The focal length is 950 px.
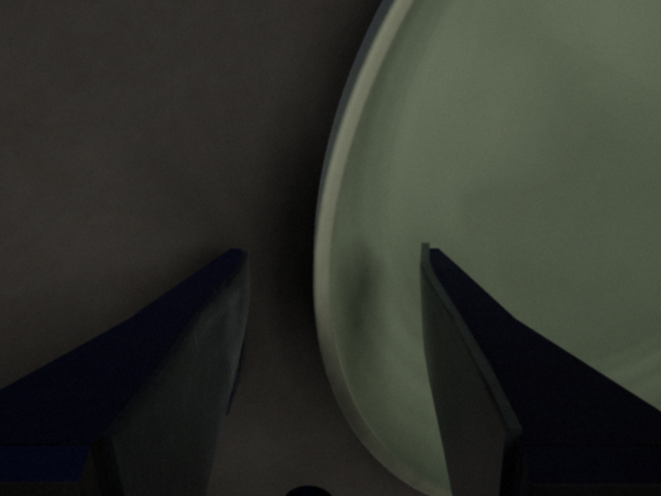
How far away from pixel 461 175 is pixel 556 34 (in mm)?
35

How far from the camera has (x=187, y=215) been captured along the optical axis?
182 mm

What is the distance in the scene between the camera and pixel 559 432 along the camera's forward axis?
0.342 ft

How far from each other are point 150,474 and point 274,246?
79 mm

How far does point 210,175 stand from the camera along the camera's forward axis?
17.9 centimetres

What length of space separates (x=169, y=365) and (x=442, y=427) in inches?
1.94

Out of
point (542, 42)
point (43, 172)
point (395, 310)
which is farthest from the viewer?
point (395, 310)

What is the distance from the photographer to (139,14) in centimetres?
15.7

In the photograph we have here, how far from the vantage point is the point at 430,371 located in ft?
0.527

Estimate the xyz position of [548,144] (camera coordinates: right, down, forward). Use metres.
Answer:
(0.048, -0.023, 0.207)

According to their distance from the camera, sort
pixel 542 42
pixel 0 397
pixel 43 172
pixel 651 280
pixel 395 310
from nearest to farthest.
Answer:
pixel 0 397, pixel 43 172, pixel 542 42, pixel 395 310, pixel 651 280

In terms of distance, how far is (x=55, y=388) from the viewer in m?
0.118

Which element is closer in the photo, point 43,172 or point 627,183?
point 43,172

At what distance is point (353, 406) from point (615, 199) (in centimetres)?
8.6

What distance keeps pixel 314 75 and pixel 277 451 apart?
3.76 inches

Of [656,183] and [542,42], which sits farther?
[656,183]

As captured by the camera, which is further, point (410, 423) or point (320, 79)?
point (410, 423)

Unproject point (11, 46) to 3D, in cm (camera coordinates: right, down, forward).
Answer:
(-5.0, -3.2, 15.1)

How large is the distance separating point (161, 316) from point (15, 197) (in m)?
0.043

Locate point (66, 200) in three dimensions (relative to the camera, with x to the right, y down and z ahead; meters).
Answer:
(-0.046, -0.008, 0.169)

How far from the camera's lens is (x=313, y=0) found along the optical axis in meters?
0.168

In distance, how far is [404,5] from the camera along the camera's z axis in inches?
5.67

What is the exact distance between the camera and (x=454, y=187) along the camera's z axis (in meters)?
0.202
